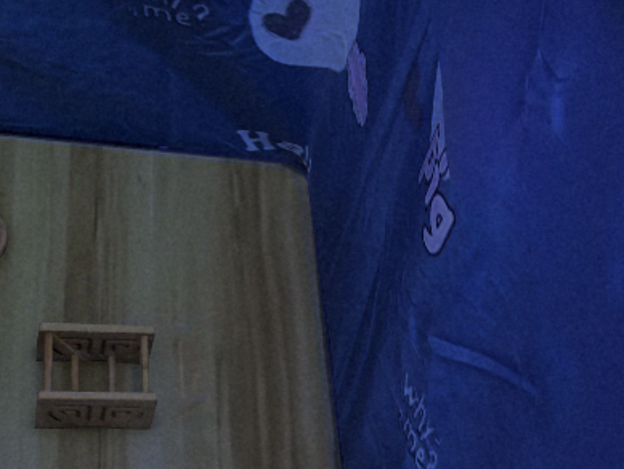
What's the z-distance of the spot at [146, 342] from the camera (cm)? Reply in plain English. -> Along the camera's viewing axis, the spot at [146, 342] is 108.5 cm out.
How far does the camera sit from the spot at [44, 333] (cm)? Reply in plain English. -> The spot at [44, 333] sits 106.7 cm from the camera.
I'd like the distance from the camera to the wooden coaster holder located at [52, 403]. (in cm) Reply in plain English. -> From the viewpoint of this photo, the wooden coaster holder located at [52, 403] is 103.1 cm away.
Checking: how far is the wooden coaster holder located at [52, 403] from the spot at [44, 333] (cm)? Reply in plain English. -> The actual distance between the wooden coaster holder located at [52, 403] and the spot at [44, 333] is close to 7.2 cm.
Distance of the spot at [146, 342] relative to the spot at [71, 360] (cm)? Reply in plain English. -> The real-world distance between the spot at [71, 360] and the spot at [146, 342] is approximately 8.0 cm.
